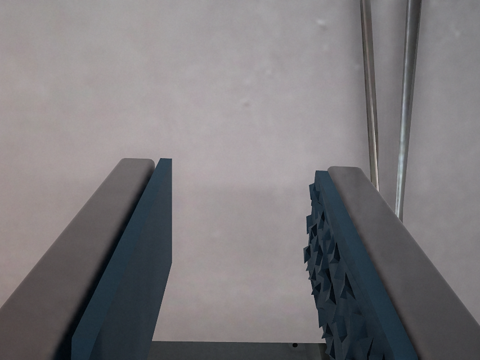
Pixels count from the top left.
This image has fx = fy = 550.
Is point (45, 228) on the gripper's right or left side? Left
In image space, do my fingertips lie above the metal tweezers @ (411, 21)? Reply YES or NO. NO
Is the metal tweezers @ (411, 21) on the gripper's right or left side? Right
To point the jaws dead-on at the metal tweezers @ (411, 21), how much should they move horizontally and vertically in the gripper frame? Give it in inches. 1.5 in right / 1.2 in up
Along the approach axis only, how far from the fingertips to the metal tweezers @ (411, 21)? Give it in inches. 1.5 in
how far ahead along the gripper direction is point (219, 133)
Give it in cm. 4.4 cm
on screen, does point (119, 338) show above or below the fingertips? Below
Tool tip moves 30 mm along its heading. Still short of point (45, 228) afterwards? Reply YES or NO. YES
